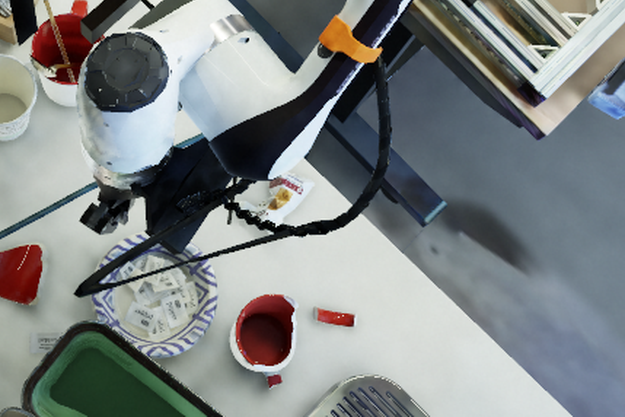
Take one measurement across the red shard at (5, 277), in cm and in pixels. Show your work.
Physical size ≈ 6.2 cm
Edge pixels: (1, 297), (13, 246)
Apparent size = sqrt((13 - 1)^2 + (297 - 246)^2) = 52 px
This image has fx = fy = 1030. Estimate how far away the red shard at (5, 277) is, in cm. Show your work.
Depth = focal length * physical size / apparent size = 1030 * 6.2 / 52 = 122.8 cm
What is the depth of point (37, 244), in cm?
125.5
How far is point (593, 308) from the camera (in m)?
2.246
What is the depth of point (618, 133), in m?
2.361
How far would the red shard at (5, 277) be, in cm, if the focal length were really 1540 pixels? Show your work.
Depth = focal length * physical size / apparent size = 1540 * 6.2 / 52 = 183.6 cm
